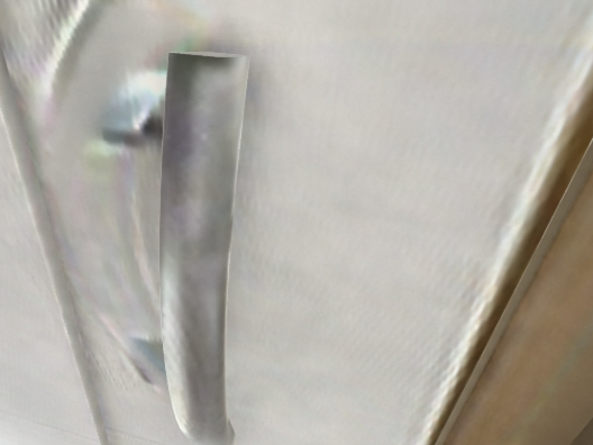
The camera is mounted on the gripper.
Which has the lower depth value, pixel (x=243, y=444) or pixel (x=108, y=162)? pixel (x=108, y=162)
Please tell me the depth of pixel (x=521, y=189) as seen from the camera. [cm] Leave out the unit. 13.1
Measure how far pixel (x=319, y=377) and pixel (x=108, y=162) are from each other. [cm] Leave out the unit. 10.4
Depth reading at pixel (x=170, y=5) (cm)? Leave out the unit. 11.5
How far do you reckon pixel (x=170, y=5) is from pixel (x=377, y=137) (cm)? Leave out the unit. 5.6
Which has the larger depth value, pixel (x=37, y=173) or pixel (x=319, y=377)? pixel (x=319, y=377)
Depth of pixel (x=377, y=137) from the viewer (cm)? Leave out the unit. 12.8
